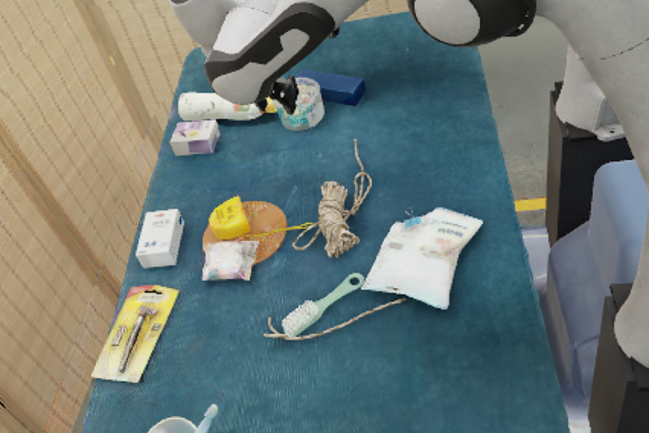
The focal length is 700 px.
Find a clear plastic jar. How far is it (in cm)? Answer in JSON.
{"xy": [305, 124], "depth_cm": 144.6}
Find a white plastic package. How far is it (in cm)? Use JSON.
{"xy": [398, 269], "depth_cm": 110.3}
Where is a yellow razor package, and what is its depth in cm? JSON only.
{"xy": [125, 359], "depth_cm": 112.2}
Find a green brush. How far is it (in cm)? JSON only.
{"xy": [291, 325], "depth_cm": 110.6}
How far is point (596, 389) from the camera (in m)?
1.17
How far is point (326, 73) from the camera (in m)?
1.52
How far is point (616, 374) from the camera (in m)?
1.00
